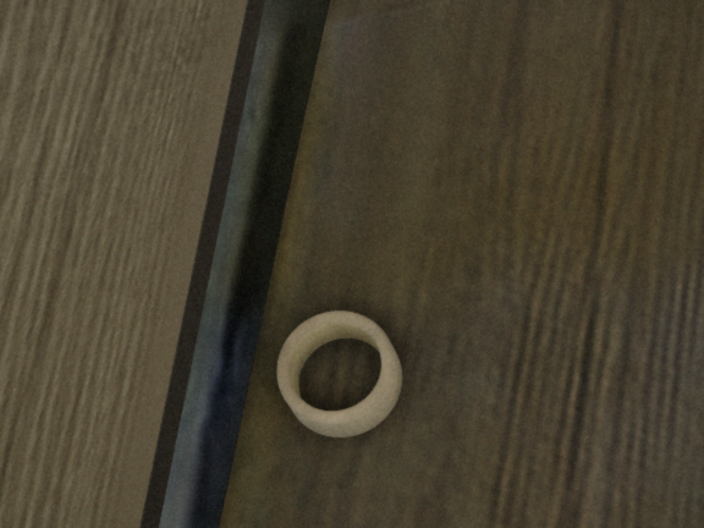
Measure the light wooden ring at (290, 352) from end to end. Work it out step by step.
Physical size ≈ 4.3 cm
Opposite edges: (307, 320), (372, 428)
Apparent size = √((372 − 307)² + (428 − 320)²) = 126 px
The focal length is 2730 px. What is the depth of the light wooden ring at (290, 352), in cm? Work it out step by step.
Distance = focal length × physical size ÷ apparent size = 2730 × 4.3 ÷ 126 = 93.2 cm
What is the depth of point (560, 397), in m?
0.91
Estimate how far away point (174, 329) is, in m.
0.80
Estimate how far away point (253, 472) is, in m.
0.92
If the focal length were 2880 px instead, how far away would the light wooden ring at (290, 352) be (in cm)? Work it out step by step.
Distance = focal length × physical size ÷ apparent size = 2880 × 4.3 ÷ 126 = 98.3 cm
